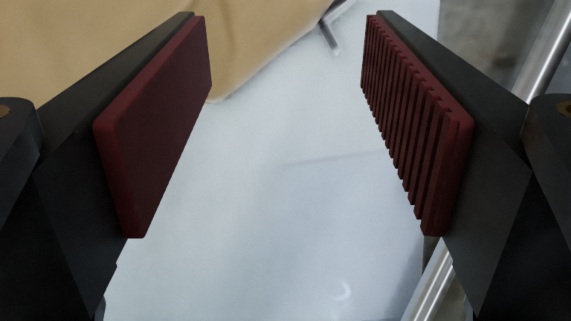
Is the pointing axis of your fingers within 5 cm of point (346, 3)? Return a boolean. true
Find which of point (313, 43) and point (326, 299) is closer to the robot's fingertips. point (313, 43)
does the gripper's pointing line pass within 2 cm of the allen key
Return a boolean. false
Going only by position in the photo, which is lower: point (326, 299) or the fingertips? point (326, 299)
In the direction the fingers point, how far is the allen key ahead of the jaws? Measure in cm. 11.9 cm
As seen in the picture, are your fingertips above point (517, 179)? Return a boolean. true
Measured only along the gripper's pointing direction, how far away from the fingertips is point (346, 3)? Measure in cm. 13.1 cm
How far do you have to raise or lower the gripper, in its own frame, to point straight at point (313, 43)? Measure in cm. 3.2 cm down
